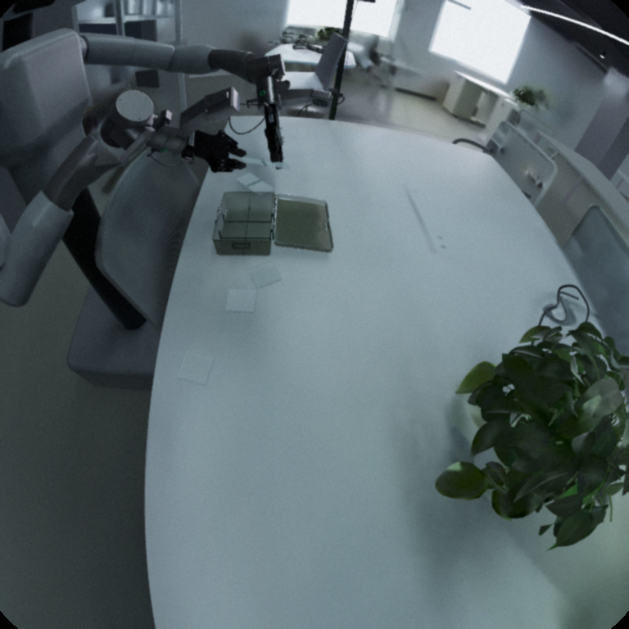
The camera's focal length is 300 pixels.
**Looking at this photo, what's the depth of the green plant at (566,432)? Answer in cm. Use a full sentence.**
The green plant at (566,432) is at a depth of 18.7 cm.

**What's the straight distance from the grey clear plastic box at (245,225) over to the green plant at (566,432)? Answer in cm. Use a full sentence.**
A string stretched from the grey clear plastic box at (245,225) to the green plant at (566,432) would measure 65.4 cm.

**From the camera, how far is the grey clear plastic box at (245,225)? Answer in cm. Use a full sentence.**
The camera sees the grey clear plastic box at (245,225) at a depth of 62.4 cm.

**Estimate how far from the lens the point at (15,292) is. Answer in cm. Use a full sentence.**
The point at (15,292) lies at roughly 30.3 cm from the camera.

**Is the short clear divider at (262,272) out past 20 cm from the camera? True or false?**
True.

**Camera distance of the point at (323,63)? Answer in cm. Use a full sentence.**
The distance from the camera to the point at (323,63) comes out to 98.3 cm.

**So how far away from us is the point at (130,186) in this picture? Answer in cm. Use a full sentence.**
Looking through the camera, the point at (130,186) is about 48.3 cm away.

**what is distance of the point at (513,370) to the camera
Answer in cm. Use a full sentence.**
The point at (513,370) is at a depth of 25.0 cm.

